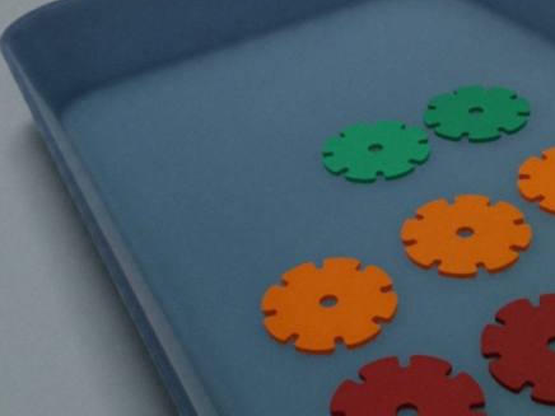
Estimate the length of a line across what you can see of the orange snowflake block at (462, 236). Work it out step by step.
Actual size ~ 3.2 cm
Endpoints: (406, 248), (528, 224)
Size in the image = sqrt((528 - 406)**2 + (248 - 224)**2) = 124 px
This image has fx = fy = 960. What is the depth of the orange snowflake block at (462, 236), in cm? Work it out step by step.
Depth = focal length * actual size / size in the image = 960 * 3.2 / 124 = 24.8 cm
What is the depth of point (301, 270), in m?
0.248
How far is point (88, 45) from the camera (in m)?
0.357
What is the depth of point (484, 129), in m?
0.295
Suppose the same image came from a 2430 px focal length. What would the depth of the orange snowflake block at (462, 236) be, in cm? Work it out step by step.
Depth = focal length * actual size / size in the image = 2430 * 3.2 / 124 = 62.7 cm
